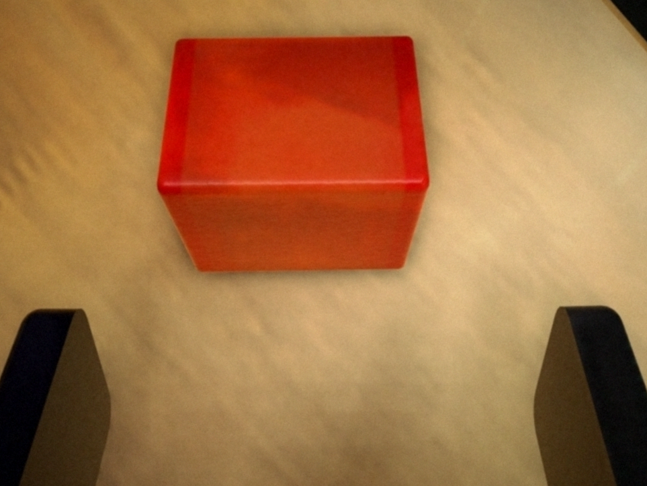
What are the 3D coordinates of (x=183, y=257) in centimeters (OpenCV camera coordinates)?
(-2.6, 0.3, 15.3)

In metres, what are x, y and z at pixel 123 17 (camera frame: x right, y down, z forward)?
(-0.037, -0.042, 0.155)

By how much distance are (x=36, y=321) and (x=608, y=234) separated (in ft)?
0.34

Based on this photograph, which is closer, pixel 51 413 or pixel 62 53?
pixel 51 413

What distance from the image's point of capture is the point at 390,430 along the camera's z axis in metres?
0.15

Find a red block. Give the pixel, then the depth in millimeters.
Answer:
(319, 155), 117 millimeters

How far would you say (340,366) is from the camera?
0.15 metres

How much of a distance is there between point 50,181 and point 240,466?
6.3 cm

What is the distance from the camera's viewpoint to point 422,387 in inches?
6.01

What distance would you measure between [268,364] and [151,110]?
52mm

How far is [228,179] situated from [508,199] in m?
0.06

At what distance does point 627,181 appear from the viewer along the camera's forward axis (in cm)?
15.4

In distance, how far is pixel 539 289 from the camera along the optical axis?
153 mm

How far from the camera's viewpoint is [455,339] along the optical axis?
0.15 metres

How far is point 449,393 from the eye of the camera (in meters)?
0.15

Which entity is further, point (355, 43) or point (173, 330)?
point (173, 330)

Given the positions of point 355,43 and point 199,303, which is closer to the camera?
point 355,43

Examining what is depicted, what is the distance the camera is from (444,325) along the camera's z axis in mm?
153
